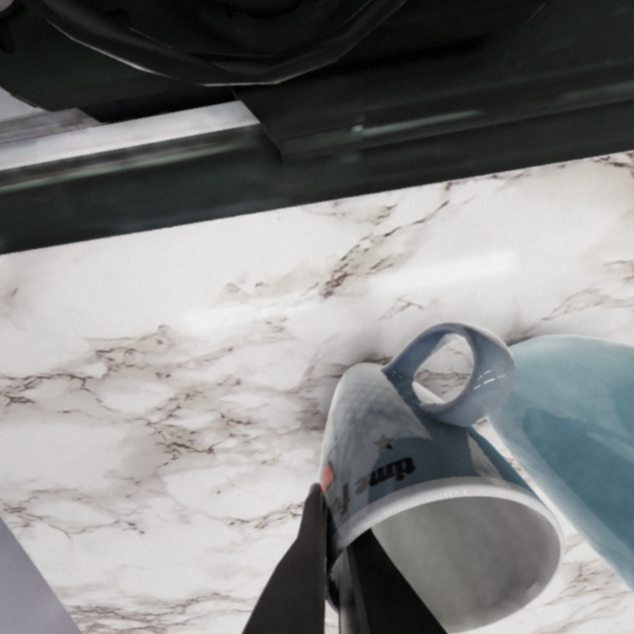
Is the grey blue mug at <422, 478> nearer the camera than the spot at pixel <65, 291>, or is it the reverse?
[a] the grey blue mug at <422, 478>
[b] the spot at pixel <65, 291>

[a] the grey blue mug at <422, 478>

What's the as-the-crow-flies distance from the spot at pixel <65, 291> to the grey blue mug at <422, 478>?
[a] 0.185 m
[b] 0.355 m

[a] 0.185 m

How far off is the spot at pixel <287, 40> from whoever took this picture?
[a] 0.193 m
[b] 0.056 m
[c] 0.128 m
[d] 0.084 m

[d] 0.084 m

